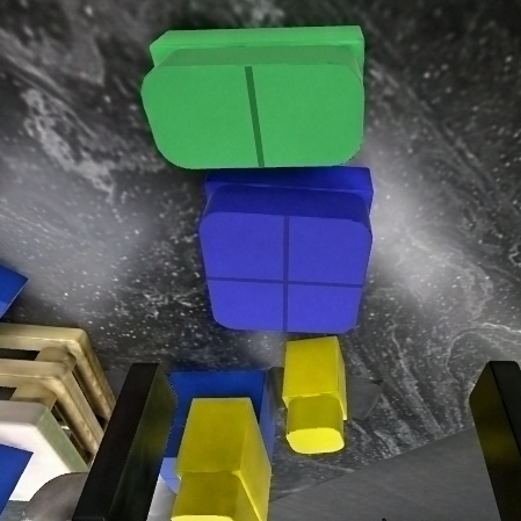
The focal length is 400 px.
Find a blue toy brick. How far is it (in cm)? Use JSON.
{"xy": [270, 226], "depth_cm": 13.5}
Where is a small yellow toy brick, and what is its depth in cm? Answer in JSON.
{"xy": [325, 391], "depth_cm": 20.8}
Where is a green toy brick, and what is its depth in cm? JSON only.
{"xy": [252, 87], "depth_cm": 10.5}
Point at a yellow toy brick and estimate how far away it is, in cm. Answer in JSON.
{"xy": [239, 489], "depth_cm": 18.7}
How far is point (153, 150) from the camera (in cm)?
15.5
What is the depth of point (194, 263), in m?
0.196
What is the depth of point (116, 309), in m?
0.218
